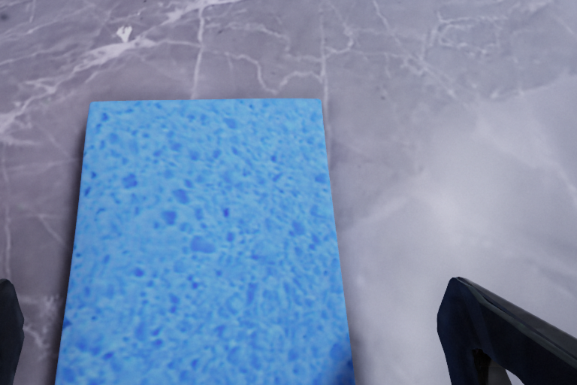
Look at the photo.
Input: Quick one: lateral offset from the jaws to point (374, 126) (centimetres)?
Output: 5.0 cm to the right
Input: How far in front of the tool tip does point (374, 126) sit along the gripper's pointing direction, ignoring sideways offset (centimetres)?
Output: around 7.5 cm
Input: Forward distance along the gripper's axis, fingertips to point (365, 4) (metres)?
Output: around 0.121 m
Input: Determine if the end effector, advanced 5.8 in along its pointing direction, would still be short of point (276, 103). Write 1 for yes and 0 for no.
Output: 0
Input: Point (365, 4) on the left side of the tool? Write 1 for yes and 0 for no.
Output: 0
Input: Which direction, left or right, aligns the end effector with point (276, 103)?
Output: right
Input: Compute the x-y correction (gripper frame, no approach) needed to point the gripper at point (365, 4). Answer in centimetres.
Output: 5.3 cm to the right, 4.6 cm up
